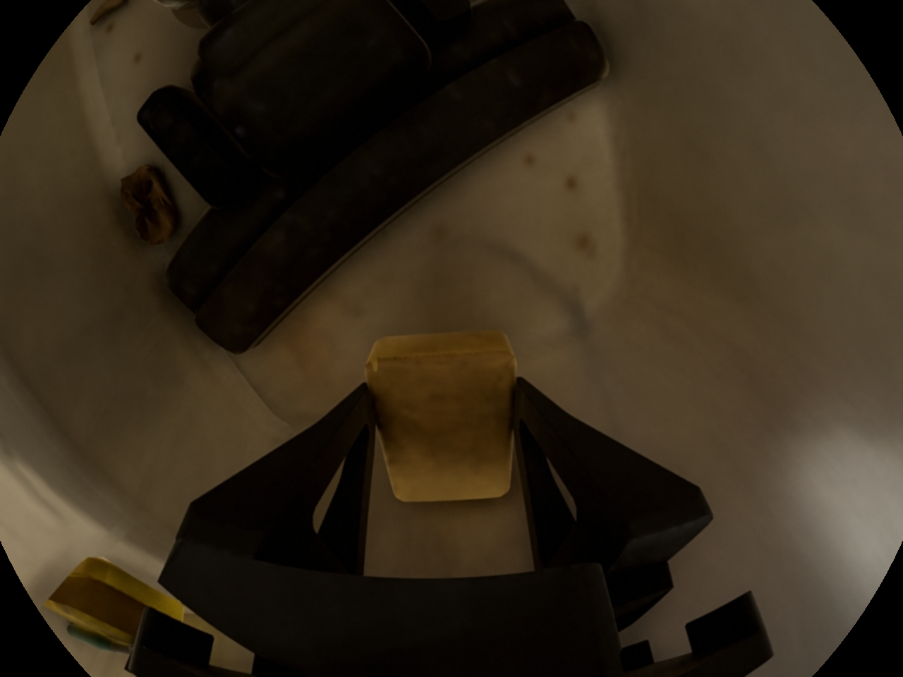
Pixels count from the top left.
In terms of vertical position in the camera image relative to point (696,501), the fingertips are further up.
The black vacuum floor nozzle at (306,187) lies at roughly 0.122m from the camera.
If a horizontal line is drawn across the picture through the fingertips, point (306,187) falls above it.
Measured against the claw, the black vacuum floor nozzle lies left.
